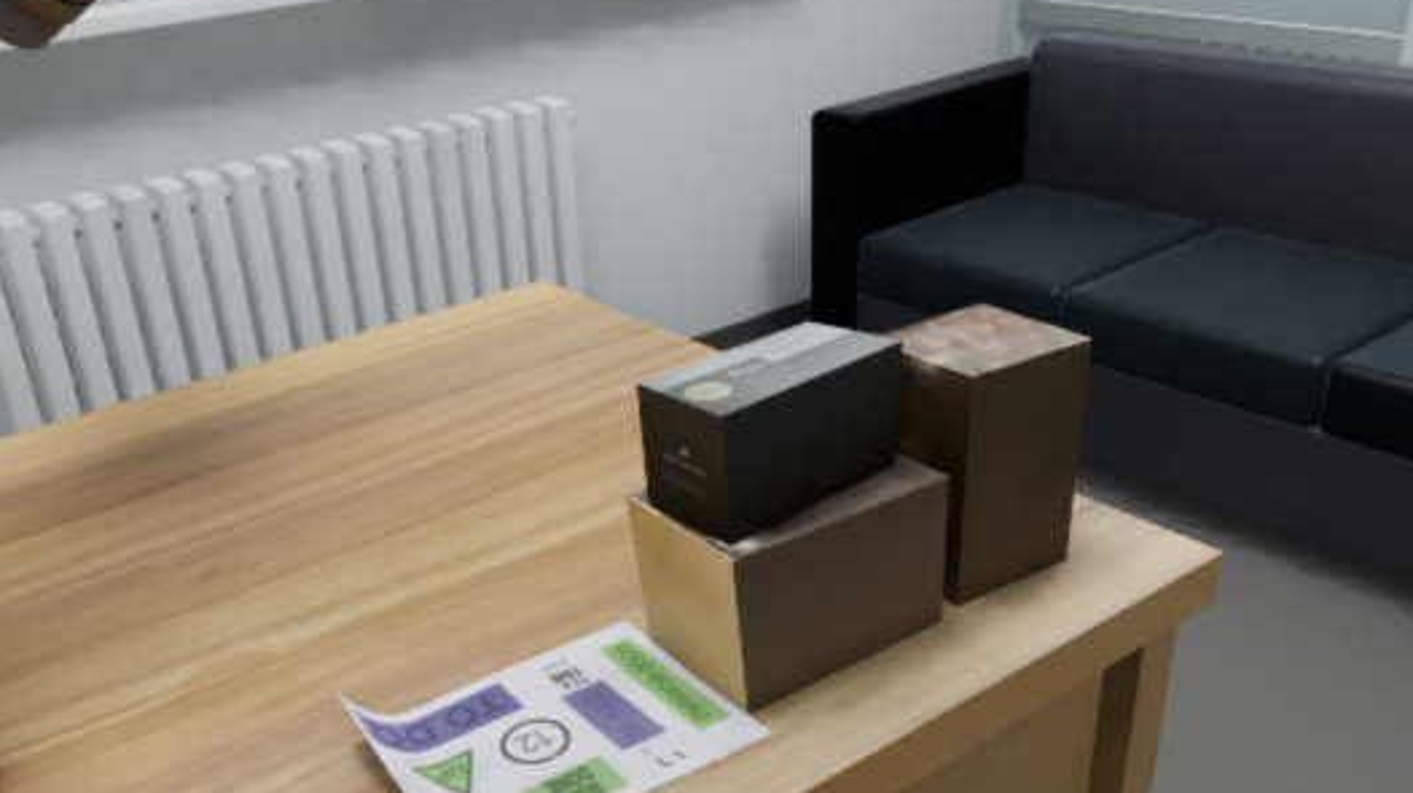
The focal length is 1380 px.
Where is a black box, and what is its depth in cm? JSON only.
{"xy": [766, 463], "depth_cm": 69.7}
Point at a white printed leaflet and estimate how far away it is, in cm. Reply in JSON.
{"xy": [592, 740], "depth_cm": 72.0}
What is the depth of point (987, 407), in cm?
75.6
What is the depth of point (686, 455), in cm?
70.1
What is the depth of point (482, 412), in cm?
110.1
